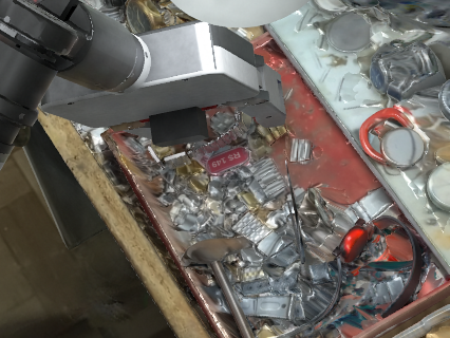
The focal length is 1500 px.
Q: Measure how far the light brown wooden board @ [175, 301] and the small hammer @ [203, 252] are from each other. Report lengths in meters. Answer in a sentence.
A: I'd say 0.05 metres.
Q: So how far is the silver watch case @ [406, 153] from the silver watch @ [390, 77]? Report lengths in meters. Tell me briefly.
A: Just about 0.07 metres.
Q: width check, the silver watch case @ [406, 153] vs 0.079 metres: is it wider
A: no
